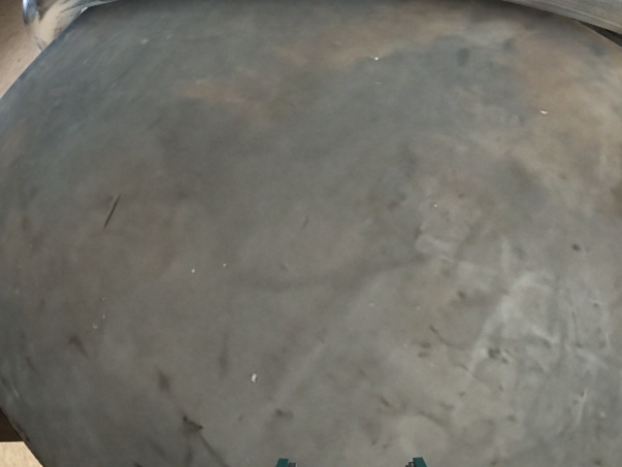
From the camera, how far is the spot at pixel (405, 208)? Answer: 25 cm
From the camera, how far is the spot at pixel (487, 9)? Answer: 31 cm
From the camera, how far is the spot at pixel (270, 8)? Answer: 35 cm
